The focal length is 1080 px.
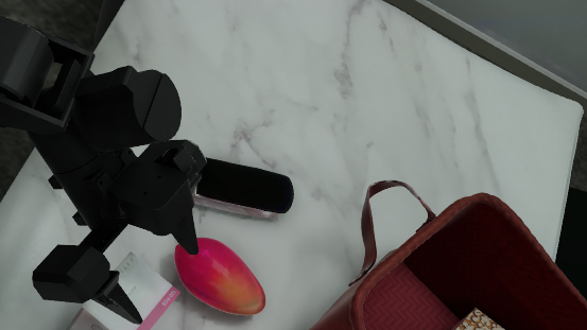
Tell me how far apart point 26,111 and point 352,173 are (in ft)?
2.01

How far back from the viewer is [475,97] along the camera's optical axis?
4.951ft

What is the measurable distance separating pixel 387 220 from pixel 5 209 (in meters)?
0.47

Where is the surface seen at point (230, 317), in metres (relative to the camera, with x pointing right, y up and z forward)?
(-0.070, -0.170, 1.201)

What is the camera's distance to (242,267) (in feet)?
3.87

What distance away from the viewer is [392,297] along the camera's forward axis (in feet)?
4.25

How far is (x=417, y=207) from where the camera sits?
1.38 m

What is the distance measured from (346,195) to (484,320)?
0.23 metres

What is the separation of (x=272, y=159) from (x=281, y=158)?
0.01m

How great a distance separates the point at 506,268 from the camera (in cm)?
124.3

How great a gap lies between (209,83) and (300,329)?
327 mm

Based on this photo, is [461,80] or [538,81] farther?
[538,81]

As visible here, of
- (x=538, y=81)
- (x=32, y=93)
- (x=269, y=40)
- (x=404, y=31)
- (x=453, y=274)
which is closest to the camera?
(x=32, y=93)

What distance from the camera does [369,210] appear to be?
118.1 cm

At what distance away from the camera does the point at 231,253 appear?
1182mm

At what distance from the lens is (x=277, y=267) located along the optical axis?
1.25 metres

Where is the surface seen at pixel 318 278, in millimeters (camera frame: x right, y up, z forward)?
(30, -133, 1271)

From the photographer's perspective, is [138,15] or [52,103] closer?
[52,103]

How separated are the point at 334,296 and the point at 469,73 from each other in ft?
1.41

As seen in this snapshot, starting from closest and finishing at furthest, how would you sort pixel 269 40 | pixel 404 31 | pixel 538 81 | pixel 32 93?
1. pixel 32 93
2. pixel 269 40
3. pixel 404 31
4. pixel 538 81

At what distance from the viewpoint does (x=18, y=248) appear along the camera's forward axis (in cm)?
113.9

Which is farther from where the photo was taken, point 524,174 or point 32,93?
point 524,174

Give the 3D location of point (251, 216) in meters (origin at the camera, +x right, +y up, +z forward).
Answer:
(-0.050, -0.061, 1.272)
